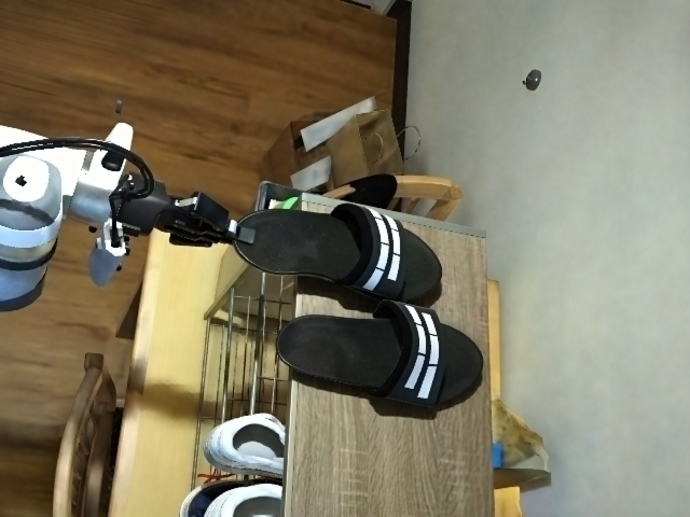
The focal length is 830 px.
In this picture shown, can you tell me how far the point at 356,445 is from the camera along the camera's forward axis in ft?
3.530

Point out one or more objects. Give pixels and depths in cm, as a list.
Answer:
- white sneaker (242, 437): 121.3 cm
- black slide (341, 256): 112.2 cm

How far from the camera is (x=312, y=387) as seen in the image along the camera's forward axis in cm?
107.9

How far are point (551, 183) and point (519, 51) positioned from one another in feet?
1.548

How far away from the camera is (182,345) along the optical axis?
5.516ft

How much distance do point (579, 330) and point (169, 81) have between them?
1.642 meters

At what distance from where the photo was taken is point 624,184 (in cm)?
166.9

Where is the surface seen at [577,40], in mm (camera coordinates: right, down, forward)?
(542, -509, 1947)

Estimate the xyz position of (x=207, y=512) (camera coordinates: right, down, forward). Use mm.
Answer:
(-192, 355, 1159)

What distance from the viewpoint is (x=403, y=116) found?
2.924 metres

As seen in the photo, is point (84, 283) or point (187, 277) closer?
point (187, 277)

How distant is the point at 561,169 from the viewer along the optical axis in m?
1.901

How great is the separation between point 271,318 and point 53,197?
89.6 centimetres

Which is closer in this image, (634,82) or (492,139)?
(634,82)

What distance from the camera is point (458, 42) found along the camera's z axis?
8.544ft

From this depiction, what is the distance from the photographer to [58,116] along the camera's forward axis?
2.550 metres

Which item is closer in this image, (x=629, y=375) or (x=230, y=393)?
(x=629, y=375)

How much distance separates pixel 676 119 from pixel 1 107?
1910 millimetres
